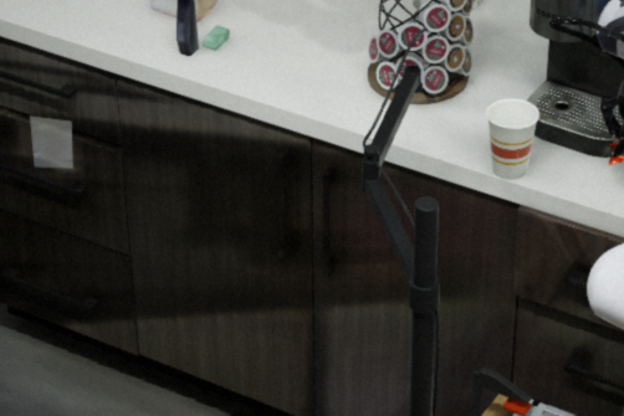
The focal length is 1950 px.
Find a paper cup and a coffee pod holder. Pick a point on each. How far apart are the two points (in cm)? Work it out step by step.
Paper cup: pixel (515, 138), depth ≈ 320.0 cm
Coffee pod holder: pixel (384, 42), depth ≈ 339.3 cm
Offset in the image plane ≈ 27.4 cm
Depth offset = 339.3 − 320.0 = 19.3 cm
Distance = √(offset in the image plane² + depth offset²) = √(27.4² + 19.3²) = 33.5 cm
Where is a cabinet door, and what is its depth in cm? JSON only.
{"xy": [249, 263], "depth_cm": 369.1}
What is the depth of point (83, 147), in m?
3.750
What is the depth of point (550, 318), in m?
3.386
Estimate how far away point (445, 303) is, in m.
3.491
